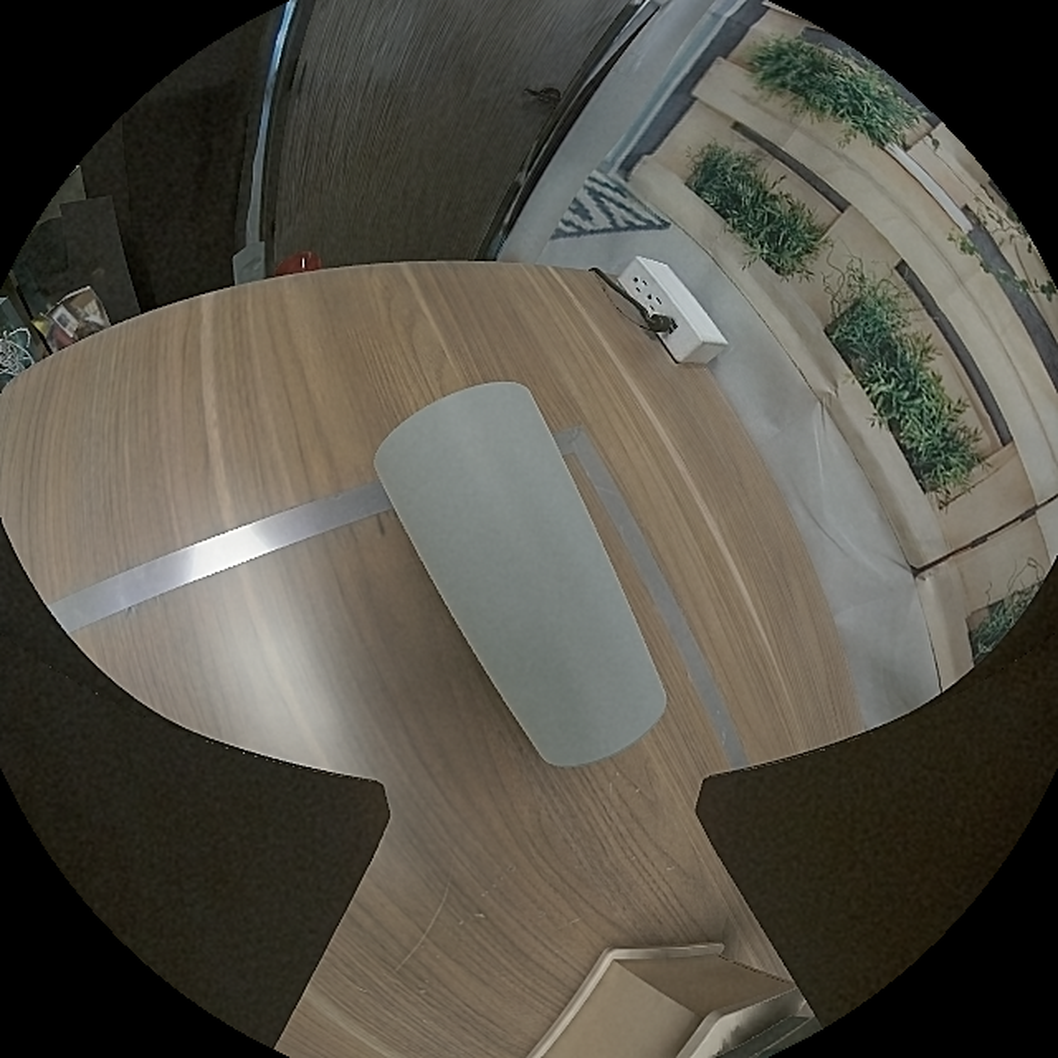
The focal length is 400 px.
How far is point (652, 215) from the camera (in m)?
0.424
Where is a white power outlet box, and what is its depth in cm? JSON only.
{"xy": [671, 295], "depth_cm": 38.1}
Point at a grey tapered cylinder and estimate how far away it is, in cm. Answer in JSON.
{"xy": [549, 605], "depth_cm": 15.5}
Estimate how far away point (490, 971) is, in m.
0.135
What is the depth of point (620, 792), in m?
0.215
